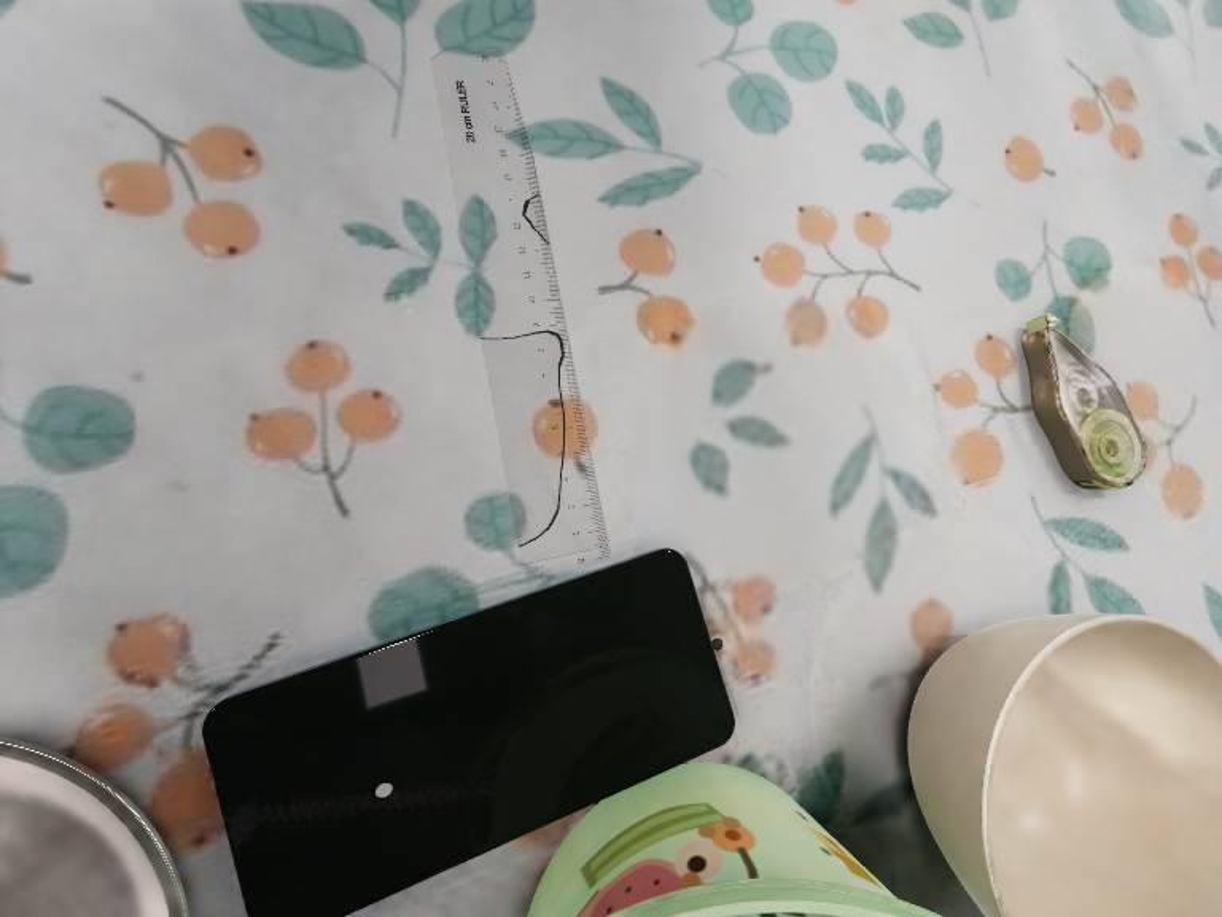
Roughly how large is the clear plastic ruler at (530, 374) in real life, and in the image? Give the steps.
True size ≈ 20.2 cm
Opposite edges: (467, 46), (565, 555)
Size in the image = √((565 − 467)² + (555 − 46)²) = 518 px
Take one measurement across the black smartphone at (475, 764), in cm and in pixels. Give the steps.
True size ≈ 7.4 cm
Opposite edges: (428, 627), (503, 844)
Size in the image = √((503 − 428)² + (844 − 627)²) = 230 px
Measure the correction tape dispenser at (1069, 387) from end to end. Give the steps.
True size ≈ 8.5 cm
Opposite edges: (1034, 318), (1121, 488)
Size in the image = √((1121 − 1034)² + (488 − 318)²) = 191 px
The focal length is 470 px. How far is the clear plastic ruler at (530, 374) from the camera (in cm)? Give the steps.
Distance from the camera = focal length × true size / size in the image = 470 × 20.2 / 518 = 18.3 cm
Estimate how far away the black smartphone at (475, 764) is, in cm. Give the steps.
Distance from the camera = focal length × true size / size in the image = 470 × 7.4 / 230 = 15.1 cm
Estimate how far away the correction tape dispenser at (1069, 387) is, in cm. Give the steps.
Distance from the camera = focal length × true size / size in the image = 470 × 8.5 / 191 = 20.9 cm
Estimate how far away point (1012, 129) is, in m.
0.24
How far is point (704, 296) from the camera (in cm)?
19.4
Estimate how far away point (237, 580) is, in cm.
15.2
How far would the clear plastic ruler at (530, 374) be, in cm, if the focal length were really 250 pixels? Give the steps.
Distance from the camera = focal length × true size / size in the image = 250 × 20.2 / 518 = 9.7 cm
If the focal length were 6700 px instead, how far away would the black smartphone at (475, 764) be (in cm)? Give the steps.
Distance from the camera = focal length × true size / size in the image = 6700 × 7.4 / 230 = 215.6 cm
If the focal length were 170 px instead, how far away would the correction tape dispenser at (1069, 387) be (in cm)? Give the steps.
Distance from the camera = focal length × true size / size in the image = 170 × 8.5 / 191 = 7.6 cm
